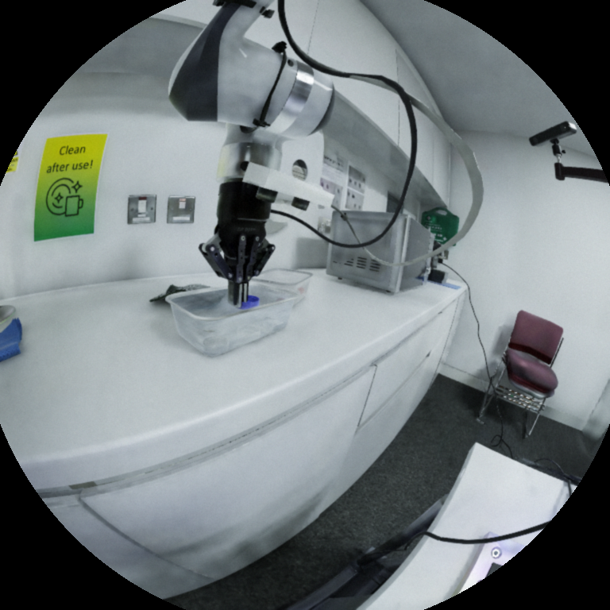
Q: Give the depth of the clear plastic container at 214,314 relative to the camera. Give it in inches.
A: ~12.7 inches
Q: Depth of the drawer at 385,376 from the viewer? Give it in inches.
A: ~17.2 inches
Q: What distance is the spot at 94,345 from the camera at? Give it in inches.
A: ~7.7 inches
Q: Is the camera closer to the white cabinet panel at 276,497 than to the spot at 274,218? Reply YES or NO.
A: YES
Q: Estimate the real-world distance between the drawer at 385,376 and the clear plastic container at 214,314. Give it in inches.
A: ~13.9 inches
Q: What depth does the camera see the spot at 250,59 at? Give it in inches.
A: ~4.2 inches
